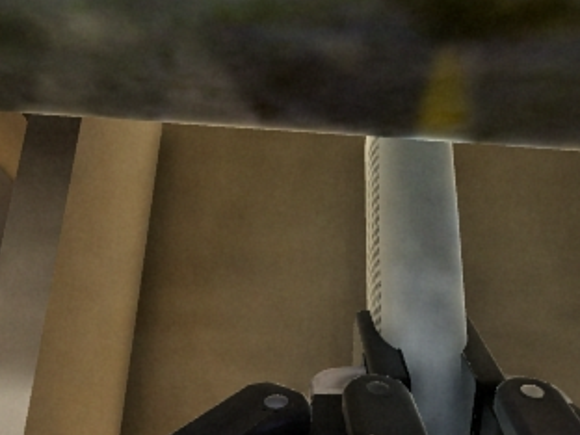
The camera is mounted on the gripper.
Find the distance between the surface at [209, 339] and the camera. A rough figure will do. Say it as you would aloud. Nineteen centimetres
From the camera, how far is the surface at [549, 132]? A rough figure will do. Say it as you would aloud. Eight centimetres
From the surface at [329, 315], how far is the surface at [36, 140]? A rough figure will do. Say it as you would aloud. Nine centimetres
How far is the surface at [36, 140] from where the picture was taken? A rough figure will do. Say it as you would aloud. Thirteen centimetres
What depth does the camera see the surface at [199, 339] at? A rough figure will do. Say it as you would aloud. Nineteen centimetres
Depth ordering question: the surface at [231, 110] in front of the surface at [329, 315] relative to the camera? Yes
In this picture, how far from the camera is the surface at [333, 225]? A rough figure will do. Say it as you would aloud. Twenty centimetres
